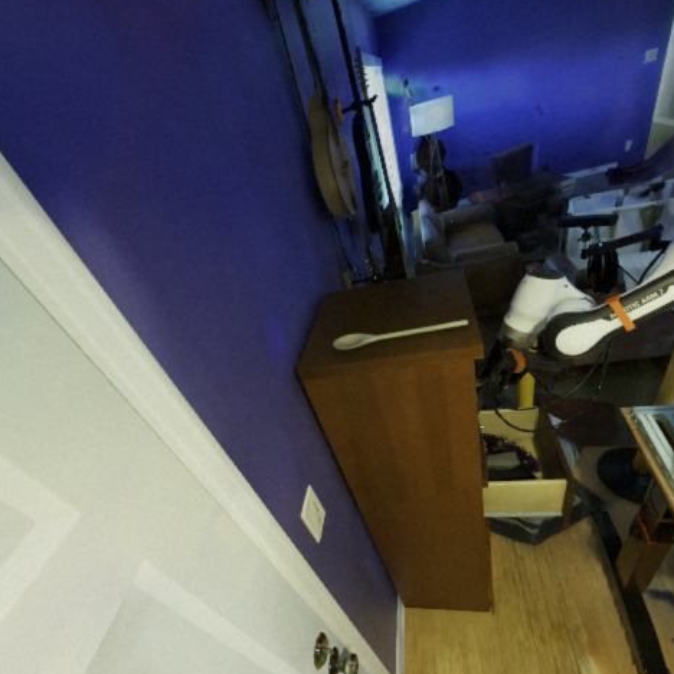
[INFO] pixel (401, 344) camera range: 78.0 cm.
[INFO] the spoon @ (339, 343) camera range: 84.4 cm.
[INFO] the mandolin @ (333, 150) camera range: 117.9 cm.
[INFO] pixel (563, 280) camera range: 75.5 cm.
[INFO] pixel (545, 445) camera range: 114.0 cm.
